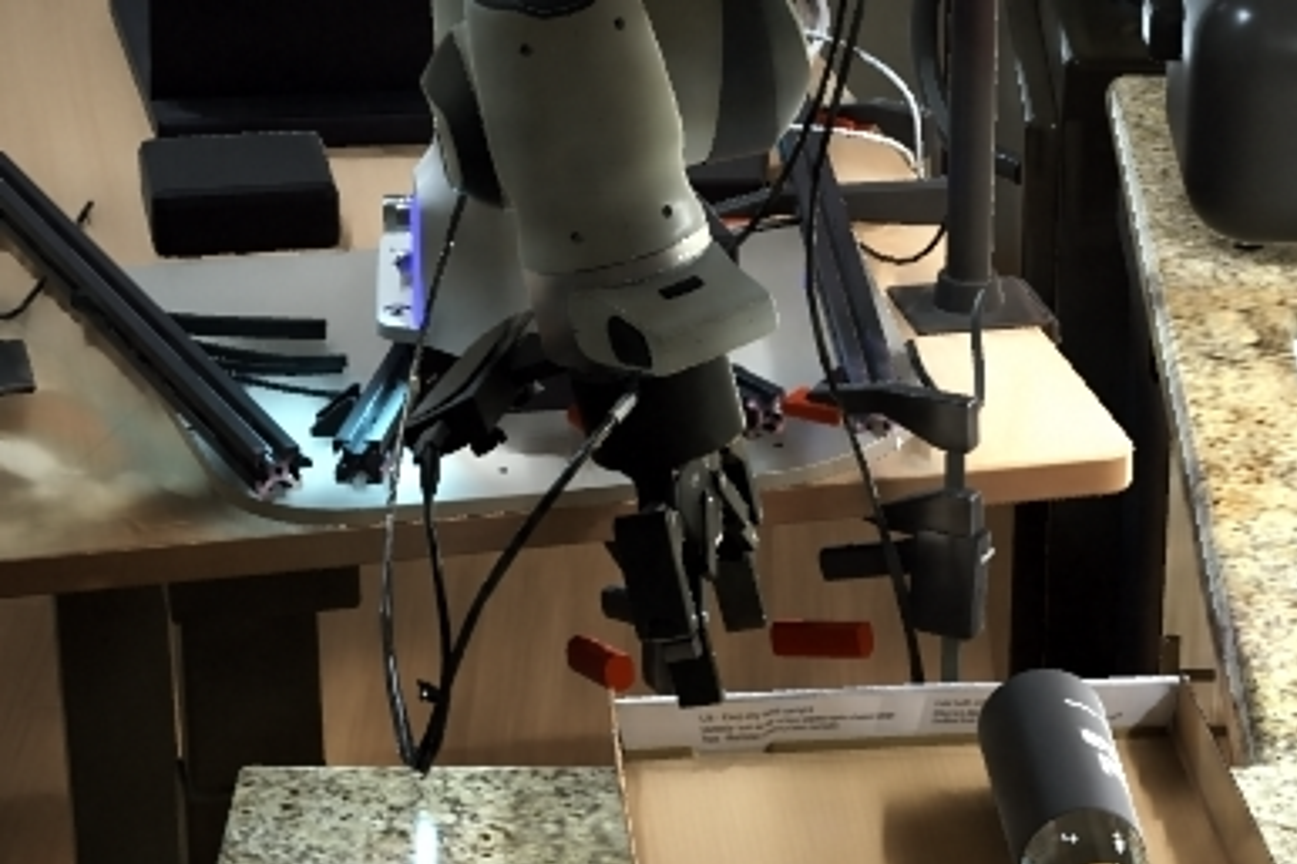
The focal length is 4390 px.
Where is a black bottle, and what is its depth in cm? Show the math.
Location: (1043, 795)
Endpoints: (1001, 815), (1125, 777)
Size in the image = √((1125 - 1001)² + (815 - 777)²) = 130 px
Actual size ≈ 6.8 cm
Distance = focal length × actual size / size in the image = 4390 × 6.8 / 130 = 229.6 cm
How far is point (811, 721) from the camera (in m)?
2.440
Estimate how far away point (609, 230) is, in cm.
198.7
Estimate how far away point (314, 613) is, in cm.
257.1
